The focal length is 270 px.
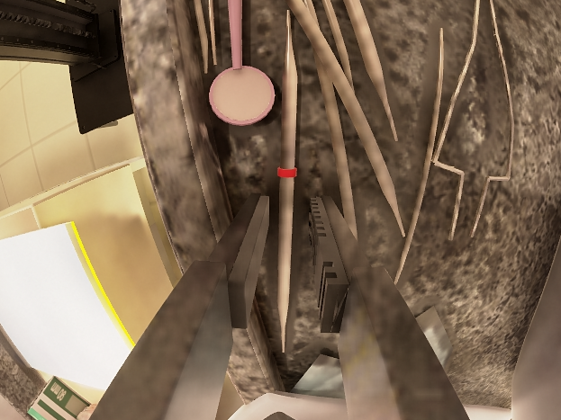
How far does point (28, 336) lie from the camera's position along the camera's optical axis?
305 millimetres

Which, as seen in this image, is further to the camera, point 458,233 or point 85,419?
point 85,419

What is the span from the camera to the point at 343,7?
0.079 metres

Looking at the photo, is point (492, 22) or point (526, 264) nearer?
point (492, 22)

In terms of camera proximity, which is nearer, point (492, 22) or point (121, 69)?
point (492, 22)

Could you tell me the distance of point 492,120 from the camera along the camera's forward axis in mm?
88

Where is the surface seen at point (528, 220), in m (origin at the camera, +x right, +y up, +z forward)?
(0.130, -0.005, 0.102)

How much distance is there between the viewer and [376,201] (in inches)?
4.07

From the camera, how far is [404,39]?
0.267 ft

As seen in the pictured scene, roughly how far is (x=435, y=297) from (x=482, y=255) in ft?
0.106

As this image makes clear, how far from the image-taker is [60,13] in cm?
38.0

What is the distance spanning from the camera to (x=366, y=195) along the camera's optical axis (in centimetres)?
10.3

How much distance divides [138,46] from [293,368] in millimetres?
168

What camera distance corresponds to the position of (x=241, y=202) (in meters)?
0.106

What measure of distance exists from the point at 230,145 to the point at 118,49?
0.750 m

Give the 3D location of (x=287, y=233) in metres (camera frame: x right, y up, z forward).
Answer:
(0.003, -0.009, 0.104)

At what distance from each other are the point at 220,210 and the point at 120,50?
0.770m
